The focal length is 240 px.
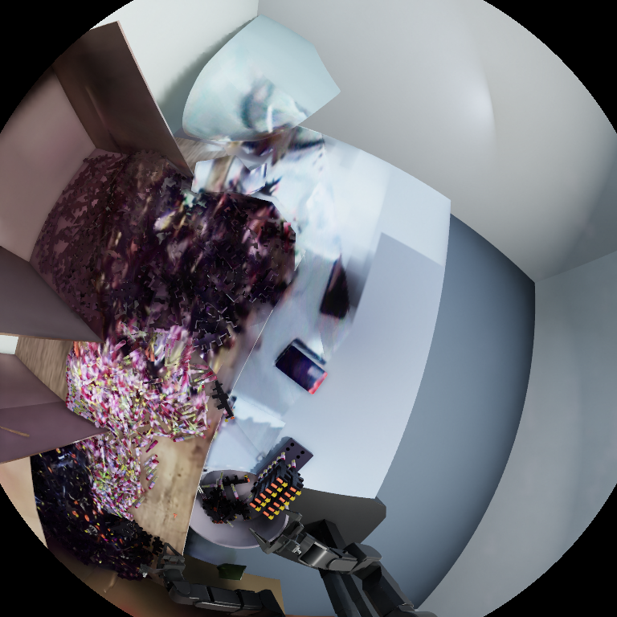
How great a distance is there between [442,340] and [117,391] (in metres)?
1.80

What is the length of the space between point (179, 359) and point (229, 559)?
1655mm

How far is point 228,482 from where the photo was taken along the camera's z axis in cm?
63.9

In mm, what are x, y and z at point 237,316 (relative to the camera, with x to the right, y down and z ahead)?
(-189, 22, 630)

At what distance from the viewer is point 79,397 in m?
0.44

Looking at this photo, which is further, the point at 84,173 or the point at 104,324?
the point at 84,173

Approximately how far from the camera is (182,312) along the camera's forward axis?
1.861 ft

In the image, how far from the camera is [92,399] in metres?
0.44

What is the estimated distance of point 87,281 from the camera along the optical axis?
45.3cm

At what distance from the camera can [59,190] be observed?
0.47 metres

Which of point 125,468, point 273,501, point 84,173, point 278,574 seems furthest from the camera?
point 278,574

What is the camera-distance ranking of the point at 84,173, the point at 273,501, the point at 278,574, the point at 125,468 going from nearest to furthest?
the point at 273,501, the point at 125,468, the point at 84,173, the point at 278,574

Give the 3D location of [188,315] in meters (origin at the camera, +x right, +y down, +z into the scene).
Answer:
(-0.312, 0.018, 0.583)

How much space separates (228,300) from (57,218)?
27.85 inches

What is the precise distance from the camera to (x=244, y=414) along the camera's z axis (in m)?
0.59

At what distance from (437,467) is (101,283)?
2108 millimetres

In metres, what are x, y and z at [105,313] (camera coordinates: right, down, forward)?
(-0.509, 0.013, 0.466)

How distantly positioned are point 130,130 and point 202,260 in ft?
1.58

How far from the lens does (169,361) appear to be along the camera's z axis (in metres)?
0.53

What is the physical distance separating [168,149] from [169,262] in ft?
1.10

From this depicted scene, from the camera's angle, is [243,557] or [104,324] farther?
[243,557]

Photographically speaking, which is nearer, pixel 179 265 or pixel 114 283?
pixel 114 283

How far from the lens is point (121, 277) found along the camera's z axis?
0.49 metres
